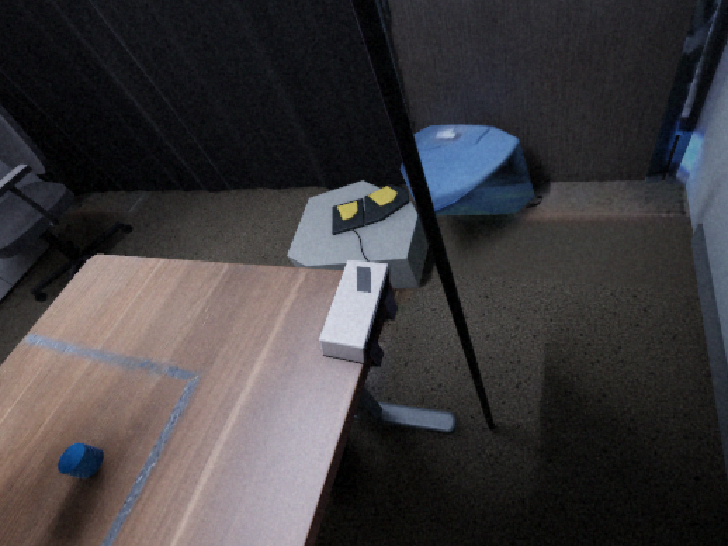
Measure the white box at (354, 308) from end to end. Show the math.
Actual span ≈ 15.0 cm
Edges: (340, 360), (368, 261)
Span in the image = sqrt((368 - 340)^2 + (360 - 261)^2) = 103 px
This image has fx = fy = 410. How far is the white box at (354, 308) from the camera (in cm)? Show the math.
Depth = focal length * actual span / span in the image = 410 * 15.0 / 103 = 59.7 cm
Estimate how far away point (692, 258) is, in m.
1.433
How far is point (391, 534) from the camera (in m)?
1.191
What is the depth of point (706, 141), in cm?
142.1
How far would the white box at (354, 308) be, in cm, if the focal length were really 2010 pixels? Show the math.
Depth = focal length * actual span / span in the image = 2010 * 15.0 / 103 = 292.7 cm
